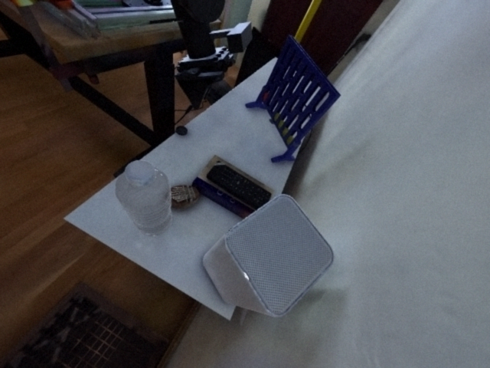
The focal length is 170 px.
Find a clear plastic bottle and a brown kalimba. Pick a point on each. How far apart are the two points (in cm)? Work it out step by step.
Clear plastic bottle: pixel (151, 208), depth ≈ 20.9 cm
Brown kalimba: pixel (187, 198), depth ≈ 36.8 cm
Gap across the image ≈ 0.9 cm
Depth gap = 36.8 − 20.9 = 15.9 cm
Total distance = √(gap across the image² + depth gap²) = √(0.9² + 15.9²) = 15.9 cm
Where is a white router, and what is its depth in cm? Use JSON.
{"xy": [277, 257], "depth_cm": 18.8}
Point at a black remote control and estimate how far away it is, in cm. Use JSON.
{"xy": [218, 174], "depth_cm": 39.1}
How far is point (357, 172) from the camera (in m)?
0.313
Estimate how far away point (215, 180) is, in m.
0.381
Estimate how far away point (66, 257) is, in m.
0.719
